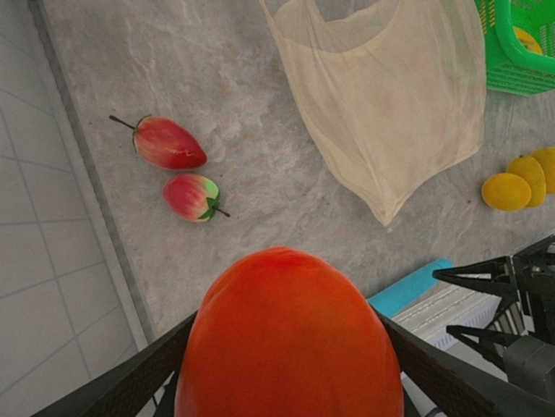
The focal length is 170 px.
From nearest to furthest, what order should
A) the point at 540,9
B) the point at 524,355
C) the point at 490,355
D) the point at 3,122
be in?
the point at 524,355 < the point at 3,122 < the point at 490,355 < the point at 540,9

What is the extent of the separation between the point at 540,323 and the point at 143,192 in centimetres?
50.7

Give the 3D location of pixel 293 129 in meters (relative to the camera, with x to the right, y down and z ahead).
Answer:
(0.026, -0.133, 0.280)

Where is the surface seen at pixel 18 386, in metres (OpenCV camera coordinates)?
(-0.216, 0.148, 0.138)

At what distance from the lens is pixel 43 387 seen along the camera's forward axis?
5.98 inches

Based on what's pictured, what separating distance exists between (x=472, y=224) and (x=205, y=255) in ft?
1.864

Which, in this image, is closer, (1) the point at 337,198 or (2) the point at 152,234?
(2) the point at 152,234

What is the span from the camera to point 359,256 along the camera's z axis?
1.009 feet

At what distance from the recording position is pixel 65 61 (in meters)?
0.210

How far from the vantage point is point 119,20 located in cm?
22.4

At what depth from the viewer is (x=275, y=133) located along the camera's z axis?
0.273 m

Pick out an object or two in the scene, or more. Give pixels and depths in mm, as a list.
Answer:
- red tapered fruit (186, 151): 202 mm
- cream bag (367, 77): 205 mm
- yellow fake lemon (514, 199): 336 mm

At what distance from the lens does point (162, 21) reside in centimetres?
23.6

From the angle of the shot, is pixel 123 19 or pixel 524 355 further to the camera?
pixel 123 19

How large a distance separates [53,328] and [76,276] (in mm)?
56

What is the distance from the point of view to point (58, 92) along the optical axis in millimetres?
236

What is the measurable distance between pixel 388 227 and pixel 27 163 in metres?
0.530

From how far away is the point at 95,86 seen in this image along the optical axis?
8.55 inches
